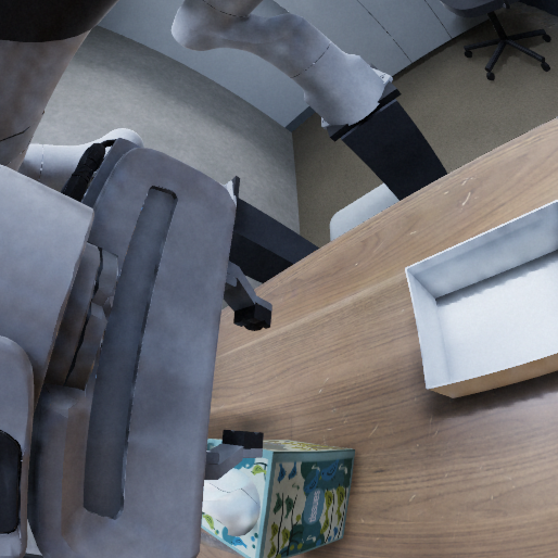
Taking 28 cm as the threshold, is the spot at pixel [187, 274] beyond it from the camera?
no
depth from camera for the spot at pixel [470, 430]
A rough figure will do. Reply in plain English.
Approximately 22 cm.
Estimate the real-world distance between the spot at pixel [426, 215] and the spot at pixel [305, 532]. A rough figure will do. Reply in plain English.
Around 39 cm.
